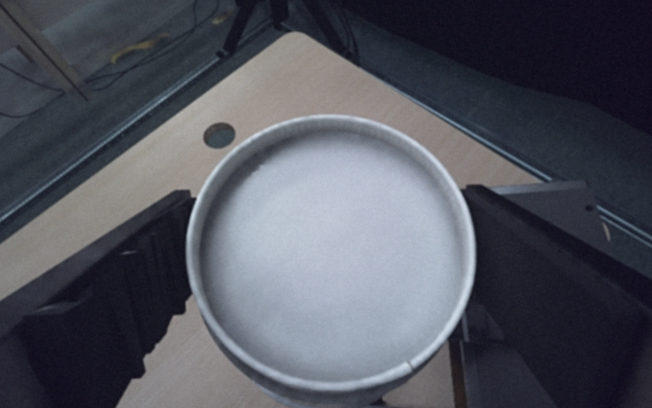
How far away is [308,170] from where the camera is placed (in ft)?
0.26

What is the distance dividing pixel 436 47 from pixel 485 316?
1.54 metres

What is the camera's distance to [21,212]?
4.094ft

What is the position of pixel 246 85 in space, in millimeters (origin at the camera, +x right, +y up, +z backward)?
(-132, 197, -545)

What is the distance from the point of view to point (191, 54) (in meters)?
1.63

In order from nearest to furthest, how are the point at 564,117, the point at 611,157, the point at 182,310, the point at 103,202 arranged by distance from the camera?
the point at 182,310, the point at 103,202, the point at 611,157, the point at 564,117

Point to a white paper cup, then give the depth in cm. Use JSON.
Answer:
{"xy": [383, 263], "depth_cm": 7.1}

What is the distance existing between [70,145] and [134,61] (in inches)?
20.59

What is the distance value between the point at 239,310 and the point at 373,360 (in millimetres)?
28

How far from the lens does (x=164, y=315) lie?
2.45 inches

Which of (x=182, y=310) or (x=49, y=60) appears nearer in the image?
(x=182, y=310)

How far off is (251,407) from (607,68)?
1600mm

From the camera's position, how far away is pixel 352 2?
5.222ft

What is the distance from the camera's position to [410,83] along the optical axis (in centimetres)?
155.2

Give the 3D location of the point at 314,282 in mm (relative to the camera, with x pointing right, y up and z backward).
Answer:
(-2, -16, -68)

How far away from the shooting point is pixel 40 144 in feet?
4.58

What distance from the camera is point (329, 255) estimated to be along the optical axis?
71 mm

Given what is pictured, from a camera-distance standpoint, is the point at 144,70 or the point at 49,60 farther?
the point at 144,70
